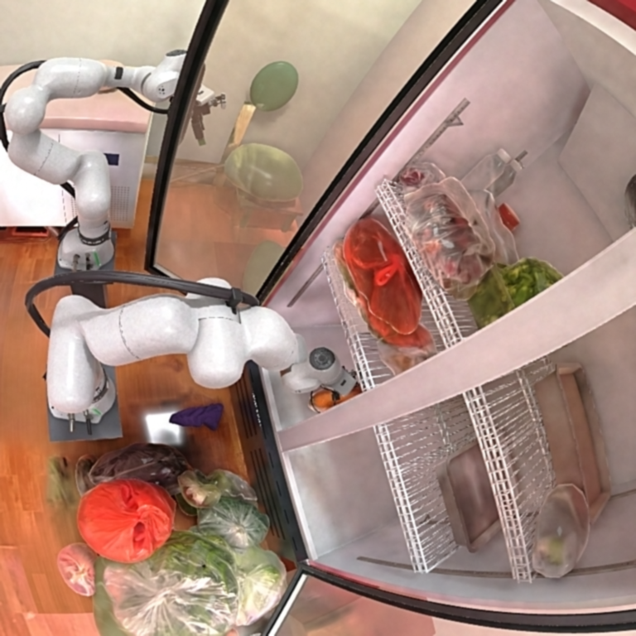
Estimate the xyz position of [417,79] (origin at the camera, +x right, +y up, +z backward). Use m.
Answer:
(0.184, 0.440, -0.472)

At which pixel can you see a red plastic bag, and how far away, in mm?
[123, 516], 735 mm

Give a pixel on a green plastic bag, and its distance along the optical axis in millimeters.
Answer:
(248, 531), 1013 millimeters

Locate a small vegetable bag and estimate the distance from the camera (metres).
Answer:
(205, 492), 0.963 metres

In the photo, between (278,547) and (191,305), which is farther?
(278,547)

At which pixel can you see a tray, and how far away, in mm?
(569, 426), 495 mm

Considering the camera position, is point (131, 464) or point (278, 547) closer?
point (131, 464)

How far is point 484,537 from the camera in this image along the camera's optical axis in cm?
61.2

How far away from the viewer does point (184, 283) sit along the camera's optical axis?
52.2 cm

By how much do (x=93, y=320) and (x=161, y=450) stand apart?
2.482 ft

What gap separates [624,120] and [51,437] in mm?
1647

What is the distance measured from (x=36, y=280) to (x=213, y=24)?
1446 millimetres

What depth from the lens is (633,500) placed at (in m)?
0.402

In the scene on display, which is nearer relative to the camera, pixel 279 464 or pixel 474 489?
pixel 474 489

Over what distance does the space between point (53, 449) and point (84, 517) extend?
0.449m

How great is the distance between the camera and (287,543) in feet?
3.253

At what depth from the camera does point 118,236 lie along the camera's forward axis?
1.528 meters

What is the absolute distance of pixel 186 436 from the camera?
127.6 cm

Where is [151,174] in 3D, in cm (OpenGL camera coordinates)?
(-106.9, 92.5, -177.5)

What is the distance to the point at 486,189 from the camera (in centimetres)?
74.5

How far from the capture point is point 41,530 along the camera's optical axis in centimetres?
75.9
